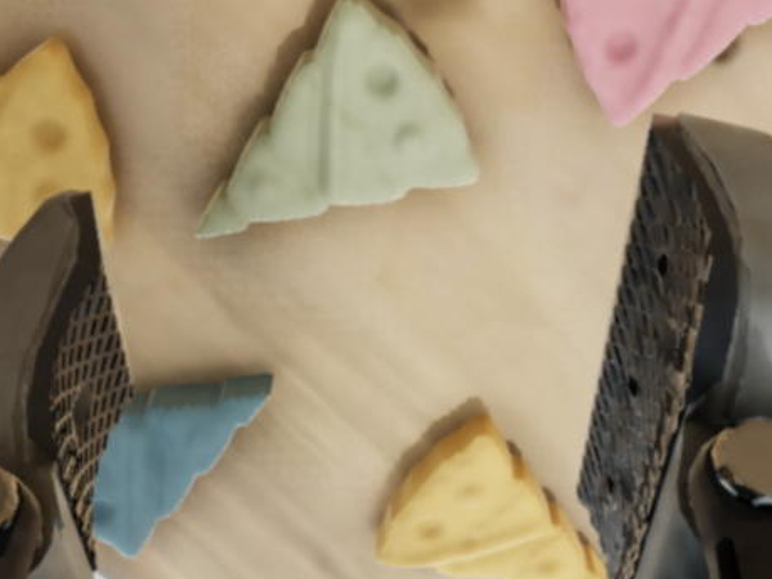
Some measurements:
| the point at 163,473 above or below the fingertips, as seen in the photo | below |
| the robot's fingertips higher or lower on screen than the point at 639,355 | higher |
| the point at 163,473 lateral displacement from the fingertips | 4.0 cm to the left |
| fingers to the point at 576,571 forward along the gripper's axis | 1.3 cm |
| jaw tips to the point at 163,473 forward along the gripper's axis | 2.2 cm |
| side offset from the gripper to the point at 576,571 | 4.1 cm to the right |
